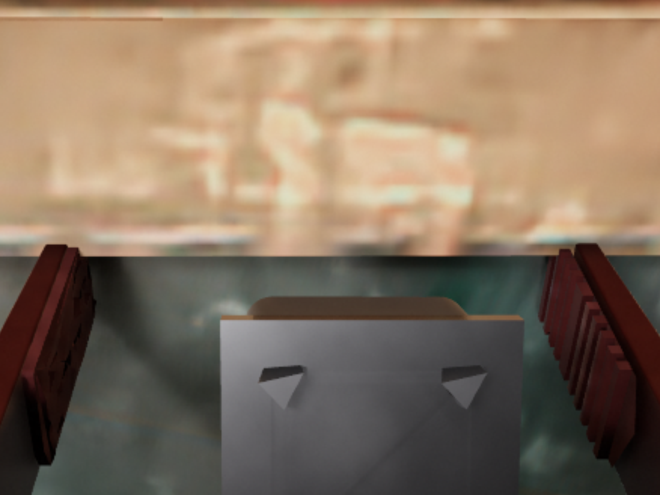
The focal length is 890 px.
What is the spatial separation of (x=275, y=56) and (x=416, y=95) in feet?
0.086

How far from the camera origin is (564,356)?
0.172m

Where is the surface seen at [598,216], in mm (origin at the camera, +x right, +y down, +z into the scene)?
(51, -6, 172)

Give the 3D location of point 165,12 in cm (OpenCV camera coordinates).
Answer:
(-2.8, -3.9, 14.6)

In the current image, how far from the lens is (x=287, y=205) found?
16.7 centimetres

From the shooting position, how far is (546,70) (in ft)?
0.514

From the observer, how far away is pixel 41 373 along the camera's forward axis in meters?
0.141

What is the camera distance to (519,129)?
0.531 ft

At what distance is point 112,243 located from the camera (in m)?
0.169

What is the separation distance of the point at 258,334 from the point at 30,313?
8.4 centimetres

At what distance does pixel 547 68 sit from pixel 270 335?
0.318 feet

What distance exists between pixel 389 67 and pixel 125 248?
2.40 inches

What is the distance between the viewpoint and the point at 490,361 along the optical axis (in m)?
0.080

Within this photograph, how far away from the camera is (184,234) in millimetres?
169

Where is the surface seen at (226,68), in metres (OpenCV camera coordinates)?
(-0.018, -0.031, 0.153)

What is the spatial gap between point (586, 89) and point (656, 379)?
52 millimetres

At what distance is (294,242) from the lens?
171 mm
